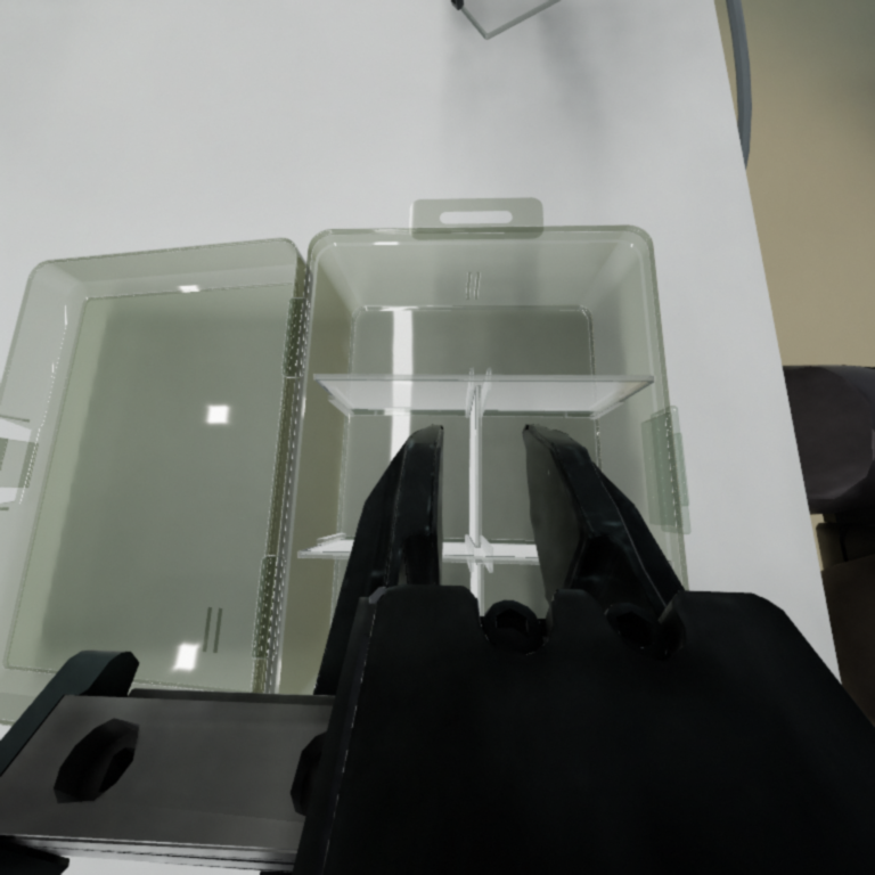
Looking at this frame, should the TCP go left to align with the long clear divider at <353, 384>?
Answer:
Yes
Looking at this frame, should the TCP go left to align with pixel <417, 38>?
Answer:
Yes
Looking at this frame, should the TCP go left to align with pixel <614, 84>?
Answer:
No
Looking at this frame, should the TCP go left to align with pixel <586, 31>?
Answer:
No
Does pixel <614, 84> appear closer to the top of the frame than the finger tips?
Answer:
Yes.
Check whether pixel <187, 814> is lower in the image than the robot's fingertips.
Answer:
Yes.
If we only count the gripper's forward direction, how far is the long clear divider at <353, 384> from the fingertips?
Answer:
About 1.7 cm along the axis.
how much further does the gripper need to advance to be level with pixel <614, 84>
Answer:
16.7 cm or so.
